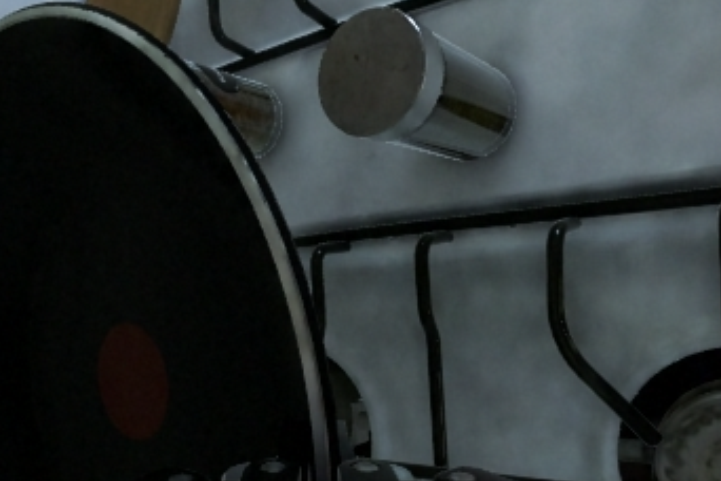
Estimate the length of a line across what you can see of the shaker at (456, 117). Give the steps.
Physical size ≈ 4.0 cm
Edge pixels: (440, 156), (480, 61)
Size in the image = √((480 − 440)² + (156 − 61)²) = 103 px
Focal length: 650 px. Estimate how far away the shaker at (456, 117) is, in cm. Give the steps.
Distance = focal length × physical size / size in the image = 650 × 4.0 / 103 = 25.2 cm
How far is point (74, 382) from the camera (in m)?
0.29
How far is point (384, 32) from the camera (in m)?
0.22
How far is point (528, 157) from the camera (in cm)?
28.4
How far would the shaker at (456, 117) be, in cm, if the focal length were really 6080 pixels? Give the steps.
Distance = focal length × physical size / size in the image = 6080 × 4.0 / 103 = 236.1 cm
